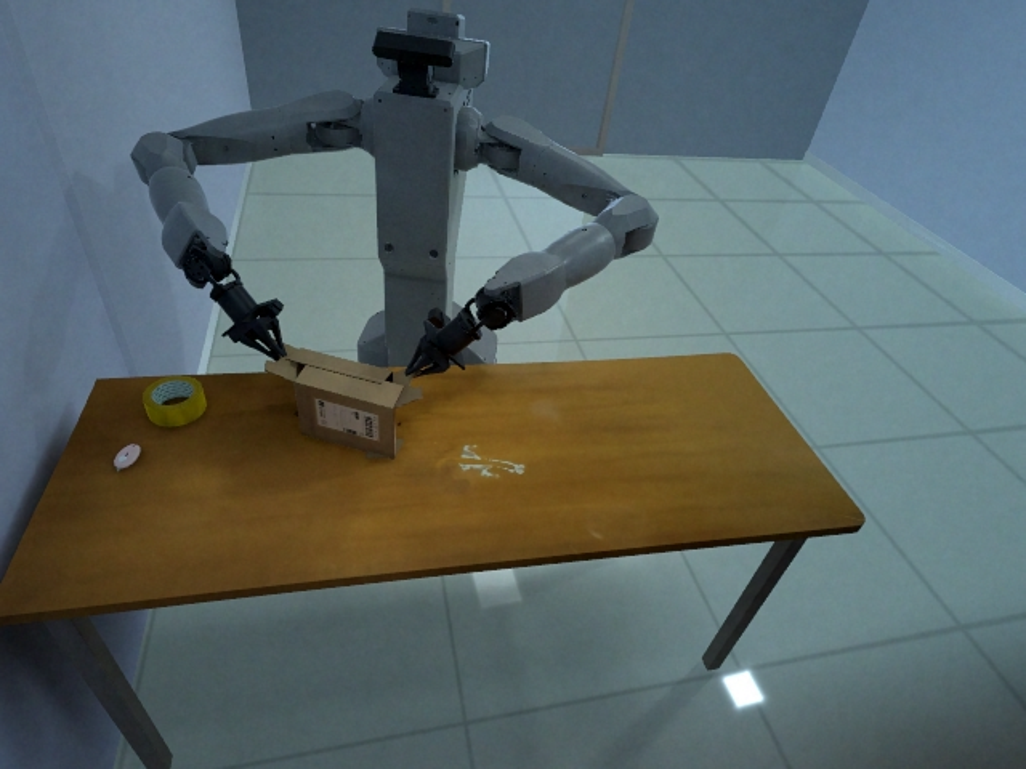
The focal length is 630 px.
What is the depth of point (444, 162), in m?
1.499
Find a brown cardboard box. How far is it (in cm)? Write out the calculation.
Position in the image: (329, 415)
Opposite edges: (330, 442), (347, 358)
Span in pixels = sqrt((347 - 330)**2 + (442 - 358)**2) = 86 px
True span ~ 17.2 cm
Distance from the camera = focal length * true span / span in pixels = 630 * 17.2 / 86 = 126.0 cm
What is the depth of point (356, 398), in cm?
116.8
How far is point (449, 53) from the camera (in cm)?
134.0
